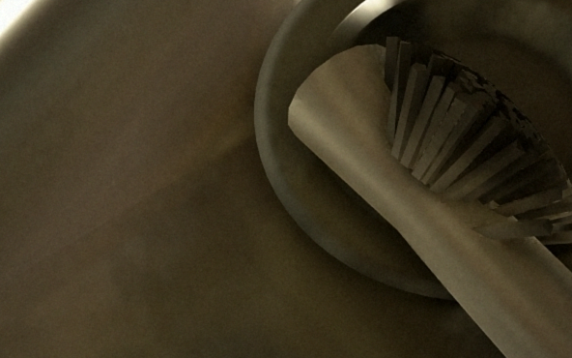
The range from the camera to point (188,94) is 57.8 cm.
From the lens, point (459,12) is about 59.4 cm away.
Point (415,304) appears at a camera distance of 54.3 cm.
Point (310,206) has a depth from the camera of 55.5 cm.
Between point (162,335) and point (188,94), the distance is 7.0 cm.
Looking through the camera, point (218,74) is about 58.1 cm away.
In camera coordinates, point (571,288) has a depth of 50.5 cm.
